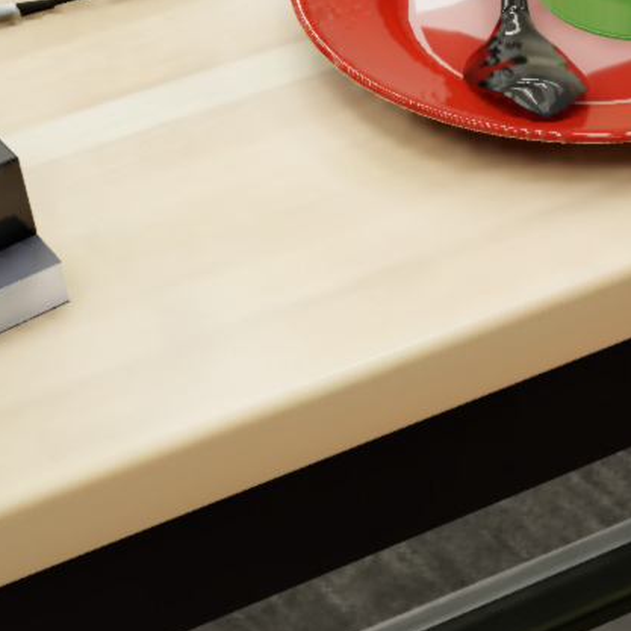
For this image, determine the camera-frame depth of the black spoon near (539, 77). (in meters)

0.710

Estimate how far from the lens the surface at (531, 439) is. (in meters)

0.726

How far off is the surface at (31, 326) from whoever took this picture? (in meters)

0.669

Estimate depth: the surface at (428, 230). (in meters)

0.696

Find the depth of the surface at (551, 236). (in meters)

0.689

